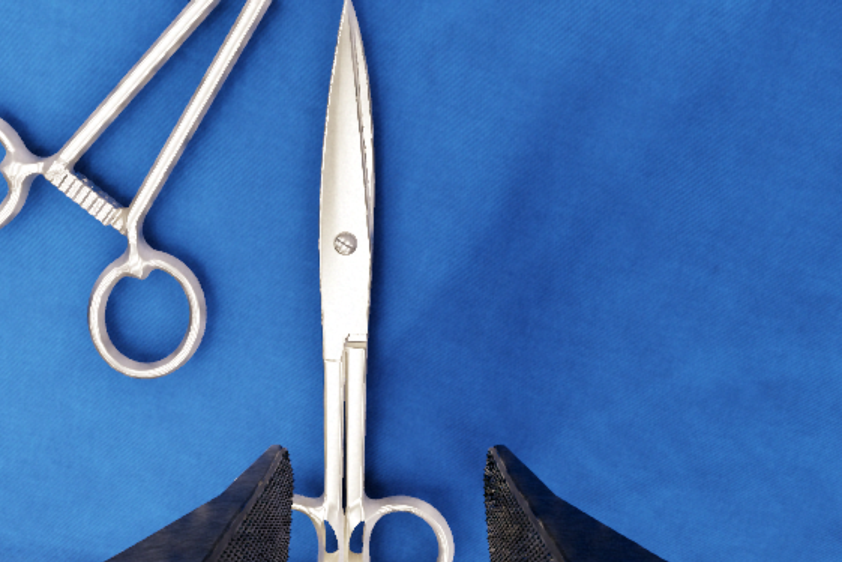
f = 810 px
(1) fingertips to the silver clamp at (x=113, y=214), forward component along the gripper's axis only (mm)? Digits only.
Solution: 49
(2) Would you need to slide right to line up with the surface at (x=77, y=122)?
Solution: No
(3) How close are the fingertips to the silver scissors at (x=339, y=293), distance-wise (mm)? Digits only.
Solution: 41
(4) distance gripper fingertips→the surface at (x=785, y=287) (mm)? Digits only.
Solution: 97
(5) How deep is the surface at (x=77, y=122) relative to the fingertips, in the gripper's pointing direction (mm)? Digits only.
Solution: 62
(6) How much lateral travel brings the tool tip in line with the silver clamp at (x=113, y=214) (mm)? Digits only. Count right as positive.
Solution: -58
